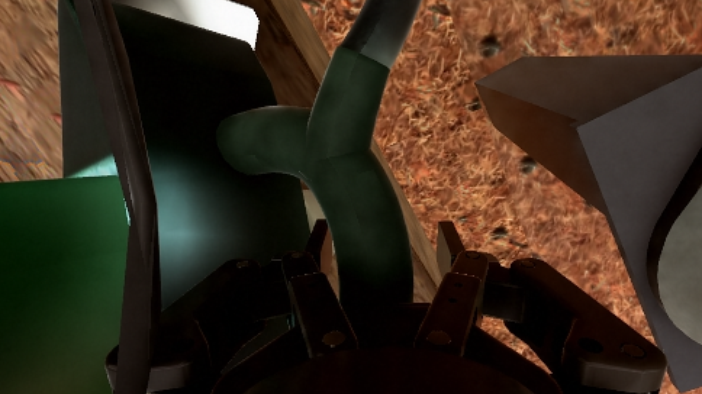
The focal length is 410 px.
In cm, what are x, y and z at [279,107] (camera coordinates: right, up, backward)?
(-2.9, 3.7, -17.6)

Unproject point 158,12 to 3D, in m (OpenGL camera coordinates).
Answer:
(-0.086, 0.084, -0.197)

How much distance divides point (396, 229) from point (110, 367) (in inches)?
3.61

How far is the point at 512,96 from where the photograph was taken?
25.81 inches

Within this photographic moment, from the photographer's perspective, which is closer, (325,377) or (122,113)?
(325,377)

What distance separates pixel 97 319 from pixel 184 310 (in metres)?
0.05

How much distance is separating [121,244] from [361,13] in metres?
0.12

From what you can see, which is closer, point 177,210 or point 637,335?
point 637,335

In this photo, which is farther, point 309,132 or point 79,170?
point 79,170

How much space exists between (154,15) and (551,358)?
21.1 centimetres

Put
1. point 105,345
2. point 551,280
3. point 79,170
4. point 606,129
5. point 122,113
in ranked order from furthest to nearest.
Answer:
point 606,129 → point 79,170 → point 105,345 → point 551,280 → point 122,113

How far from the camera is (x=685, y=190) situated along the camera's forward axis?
23.8 cm

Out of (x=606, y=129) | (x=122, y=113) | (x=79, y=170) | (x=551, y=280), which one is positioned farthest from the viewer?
(x=606, y=129)

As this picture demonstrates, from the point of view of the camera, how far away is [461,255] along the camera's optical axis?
150 mm

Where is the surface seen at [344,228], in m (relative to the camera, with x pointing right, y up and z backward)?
(-0.002, -0.011, -0.148)

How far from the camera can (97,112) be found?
0.17m

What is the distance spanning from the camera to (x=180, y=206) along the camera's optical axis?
0.554 ft

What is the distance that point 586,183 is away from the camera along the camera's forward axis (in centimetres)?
47.0

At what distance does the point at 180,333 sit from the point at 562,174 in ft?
1.90

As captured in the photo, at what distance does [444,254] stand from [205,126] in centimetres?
11.8

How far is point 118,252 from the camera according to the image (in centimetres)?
15.8

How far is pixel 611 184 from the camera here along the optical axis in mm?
250

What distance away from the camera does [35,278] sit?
5.50 inches
